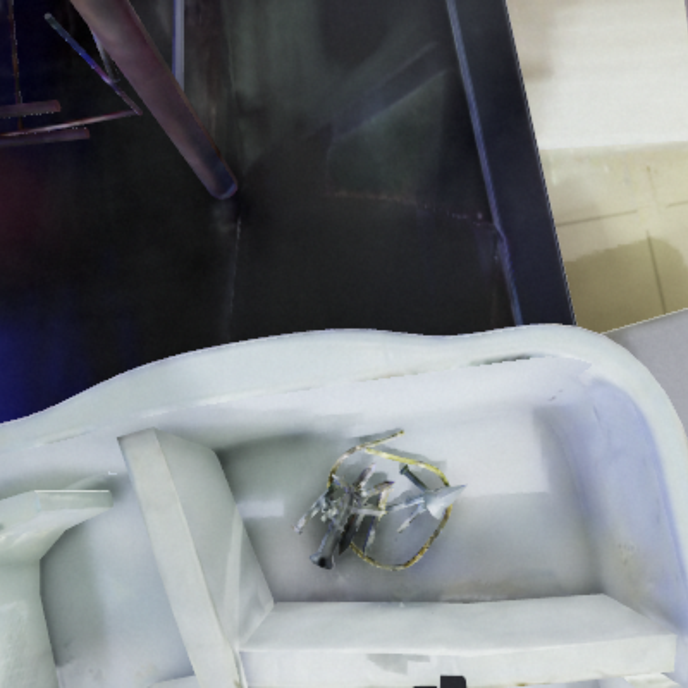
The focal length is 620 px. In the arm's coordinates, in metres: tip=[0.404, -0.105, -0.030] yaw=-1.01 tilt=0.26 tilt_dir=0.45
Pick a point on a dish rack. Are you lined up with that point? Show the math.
Dish rack: at (141, 52)
Going straight down, the gripper lands at: (435, 673)
Error right in the picture ≈ -0.081 m
Error up in the picture ≈ 0.187 m
Picture right, in the arm's axes = (cos(yaw), sin(yaw)) = (cos(-1.01), sin(-1.01)) = (0.532, -0.847)
Picture up, in the arm's axes = (-sin(yaw), cos(yaw)) = (0.847, 0.532)
Move = error right * picture right + error up * picture up = -0.081 * (0.532, -0.847) + 0.187 * (0.847, 0.532) = (0.115, 0.168) m
New position = tip + move = (0.404, -0.105) + (0.115, 0.168) = (0.519, 0.063) m
Length of the move = sqrt(0.115^2 + 0.168^2) = 0.204 m
Lined up (within 0.02 m)? 0.204 >= 0.02, so no
